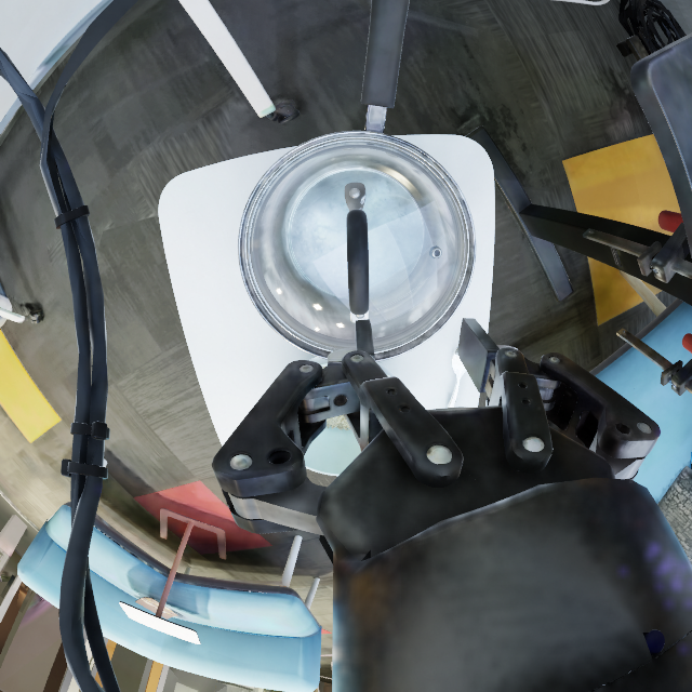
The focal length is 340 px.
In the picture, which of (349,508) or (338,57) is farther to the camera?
(338,57)

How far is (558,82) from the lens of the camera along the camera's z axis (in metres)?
0.660

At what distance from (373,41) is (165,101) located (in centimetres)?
96.8

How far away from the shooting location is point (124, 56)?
2.097ft

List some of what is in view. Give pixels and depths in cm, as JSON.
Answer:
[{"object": "glass pot lid", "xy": [401, 276], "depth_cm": 23.1}, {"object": "silver pot", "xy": [375, 70], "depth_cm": 16.9}]

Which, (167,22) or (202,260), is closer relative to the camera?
(202,260)

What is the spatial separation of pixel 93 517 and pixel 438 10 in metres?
1.174

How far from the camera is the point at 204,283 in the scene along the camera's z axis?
0.350 metres

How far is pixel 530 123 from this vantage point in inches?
29.03

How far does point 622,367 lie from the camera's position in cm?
63.4

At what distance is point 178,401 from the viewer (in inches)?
47.64

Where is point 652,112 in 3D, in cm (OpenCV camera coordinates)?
(24.7, -18.8, 14.5)

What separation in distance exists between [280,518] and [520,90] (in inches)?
44.23

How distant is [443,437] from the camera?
79 millimetres

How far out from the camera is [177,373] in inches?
45.32

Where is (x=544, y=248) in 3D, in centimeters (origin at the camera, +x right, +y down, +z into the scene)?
(57.2, -28.2, 83.7)

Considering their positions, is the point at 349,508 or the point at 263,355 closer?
the point at 349,508

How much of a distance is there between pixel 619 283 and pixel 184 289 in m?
1.312
